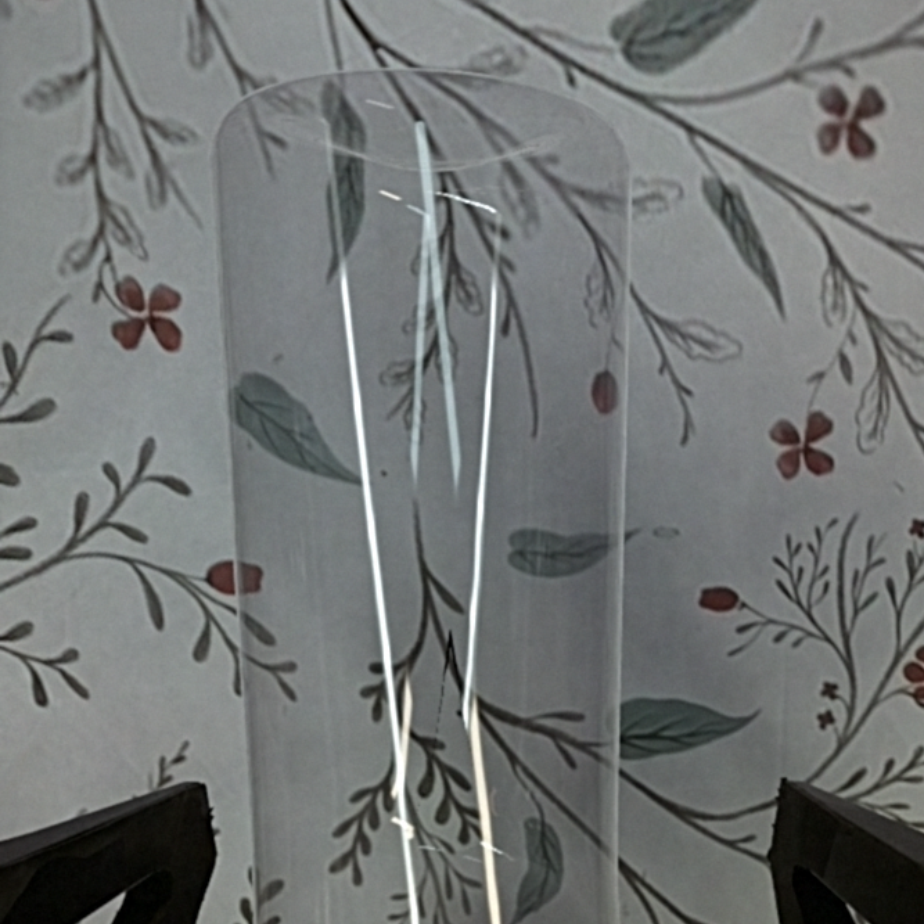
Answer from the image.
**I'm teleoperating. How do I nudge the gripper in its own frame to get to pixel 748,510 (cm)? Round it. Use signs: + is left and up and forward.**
[-5, +4, +5]

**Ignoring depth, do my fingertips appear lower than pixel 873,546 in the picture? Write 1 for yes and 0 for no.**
1

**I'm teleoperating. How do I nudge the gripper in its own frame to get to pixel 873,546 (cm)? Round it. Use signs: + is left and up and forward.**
[-8, +3, +5]

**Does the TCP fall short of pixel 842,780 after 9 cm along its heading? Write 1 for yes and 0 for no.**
0

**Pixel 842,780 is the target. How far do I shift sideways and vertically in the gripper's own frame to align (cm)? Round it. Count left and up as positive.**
[-8, -2]

